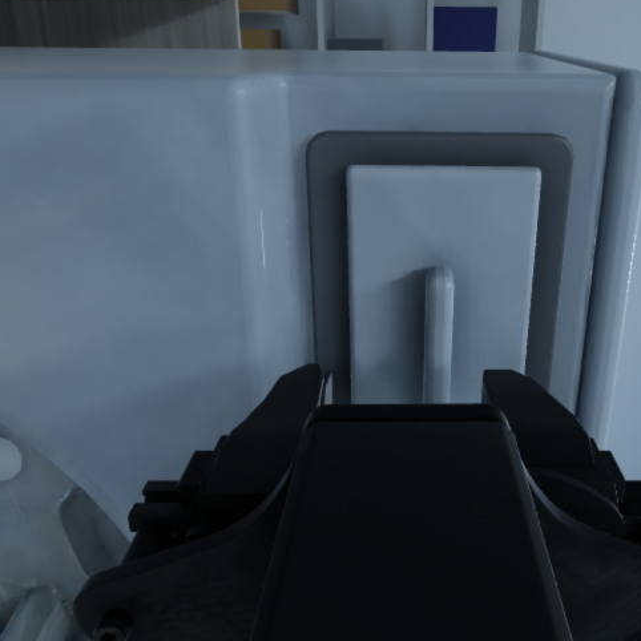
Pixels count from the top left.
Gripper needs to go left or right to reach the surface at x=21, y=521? left
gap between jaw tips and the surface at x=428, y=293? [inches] ~1 inch
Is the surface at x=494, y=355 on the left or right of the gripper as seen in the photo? right
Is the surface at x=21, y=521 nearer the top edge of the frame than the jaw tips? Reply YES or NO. NO
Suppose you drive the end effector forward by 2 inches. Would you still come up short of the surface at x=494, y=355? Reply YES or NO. NO
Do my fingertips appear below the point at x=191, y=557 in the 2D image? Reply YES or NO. NO
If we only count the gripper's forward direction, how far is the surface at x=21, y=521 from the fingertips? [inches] ~5 inches
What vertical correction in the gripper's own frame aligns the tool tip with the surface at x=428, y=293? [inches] 1 inch up
